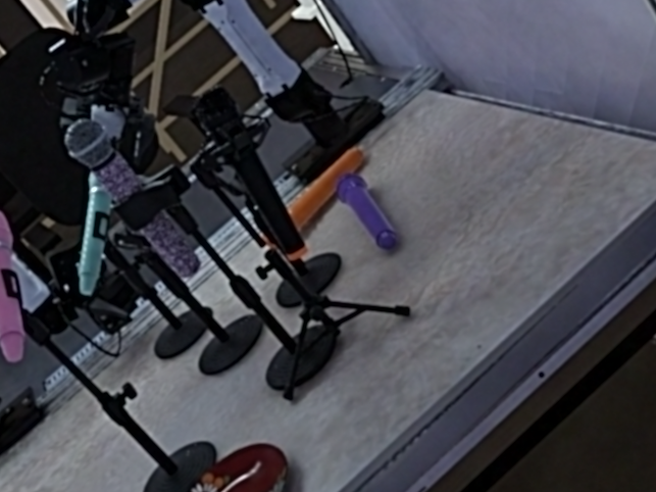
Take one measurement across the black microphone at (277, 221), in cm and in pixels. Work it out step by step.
Actual size ≈ 14.7 cm
Endpoints: (243, 157), (297, 259)
Apparent size = √((297 - 243)² + (259 - 157)²) = 115 px
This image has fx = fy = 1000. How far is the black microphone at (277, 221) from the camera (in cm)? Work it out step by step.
Depth = focal length × actual size / apparent size = 1000 × 14.7 / 115 = 127.8 cm
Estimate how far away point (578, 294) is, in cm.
109.0
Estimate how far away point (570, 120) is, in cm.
146.7
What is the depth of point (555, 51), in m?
1.365
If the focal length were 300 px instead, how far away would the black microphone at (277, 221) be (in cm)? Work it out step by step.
Depth = focal length × actual size / apparent size = 300 × 14.7 / 115 = 38.3 cm
